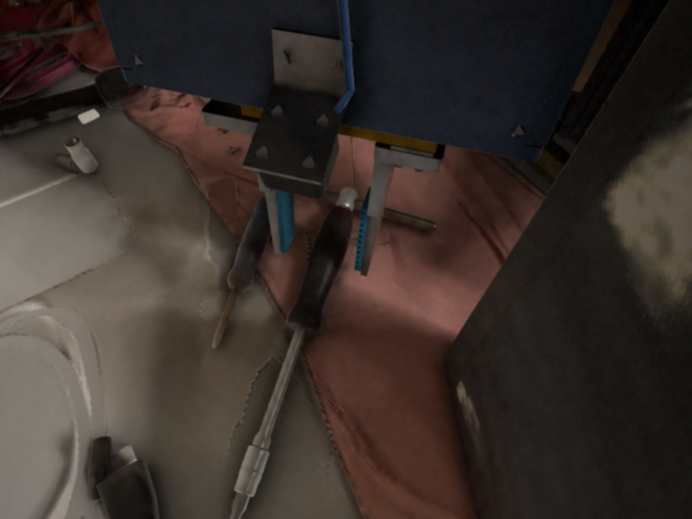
* **the small screwdriver at (248, 257) distance from lens:** 10 in
* **Distance (the long black strip at (33, 113), point (644, 234)):** 16 in
* **the black handled screwdriver at (319, 283) to the small screwdriver at (248, 257) dist:** 2 in
